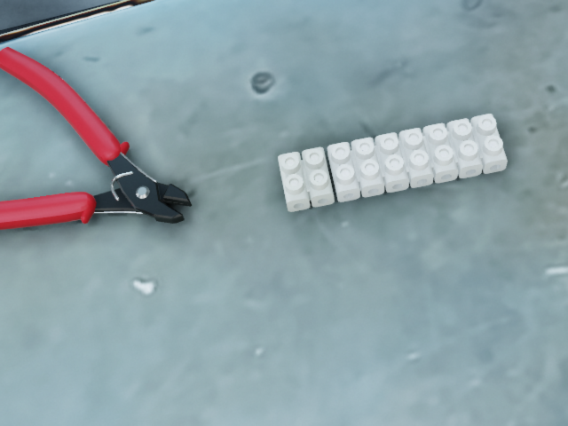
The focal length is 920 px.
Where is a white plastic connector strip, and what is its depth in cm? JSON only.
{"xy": [406, 167], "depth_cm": 40.1}
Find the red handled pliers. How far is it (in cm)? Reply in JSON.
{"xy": [17, 214], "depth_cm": 40.8}
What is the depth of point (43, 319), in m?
0.397
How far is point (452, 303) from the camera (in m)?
0.382
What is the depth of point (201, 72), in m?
0.445
